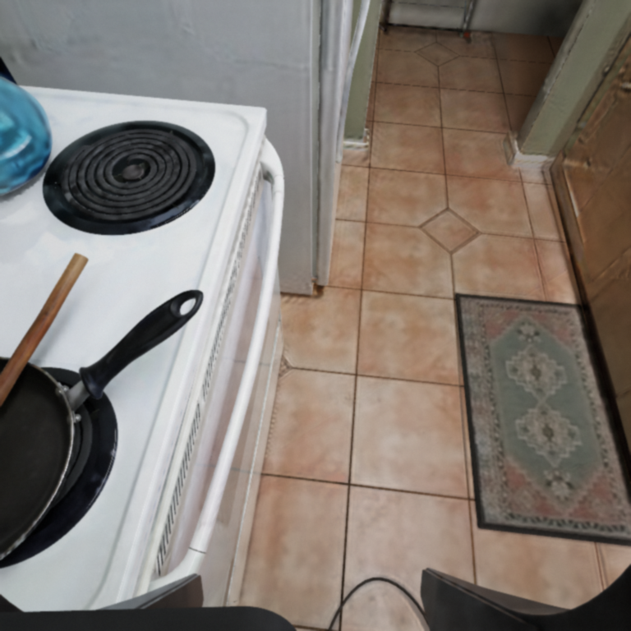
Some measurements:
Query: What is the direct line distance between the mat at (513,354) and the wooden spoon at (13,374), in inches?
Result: Just about 57.6 inches.
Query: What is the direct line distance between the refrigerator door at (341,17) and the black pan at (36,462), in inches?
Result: Just about 33.5 inches.
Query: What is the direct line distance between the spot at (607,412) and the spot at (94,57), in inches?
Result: Just about 68.3 inches.
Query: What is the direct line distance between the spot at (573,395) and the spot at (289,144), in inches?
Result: Just about 47.8 inches.
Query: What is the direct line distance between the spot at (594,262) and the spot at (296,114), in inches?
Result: Just about 48.3 inches.
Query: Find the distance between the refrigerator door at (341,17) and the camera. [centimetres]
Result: Roughly 78.3 centimetres.
